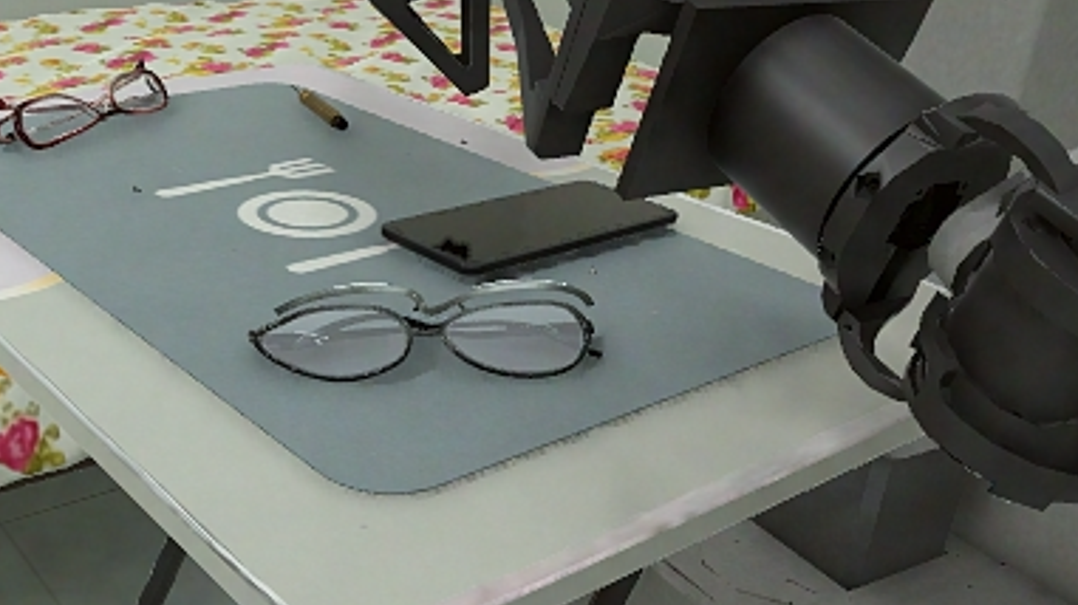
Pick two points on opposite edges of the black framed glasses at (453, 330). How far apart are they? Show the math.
Physical size: about 14.3 cm
Edge pixels: (246, 333), (594, 328)
Size in pixels = sqrt((594 - 246)^2 + (333 - 328)^2) = 348 px
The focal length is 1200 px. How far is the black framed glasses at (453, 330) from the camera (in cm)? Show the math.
Depth = focal length * physical size / size in pixels = 1200 * 14.3 / 348 = 49.3 cm
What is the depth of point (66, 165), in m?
0.69
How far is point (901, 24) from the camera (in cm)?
38.5
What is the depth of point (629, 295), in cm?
56.8
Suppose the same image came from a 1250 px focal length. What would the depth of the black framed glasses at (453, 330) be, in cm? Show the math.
Depth = focal length * physical size / size in pixels = 1250 * 14.3 / 348 = 51.4 cm
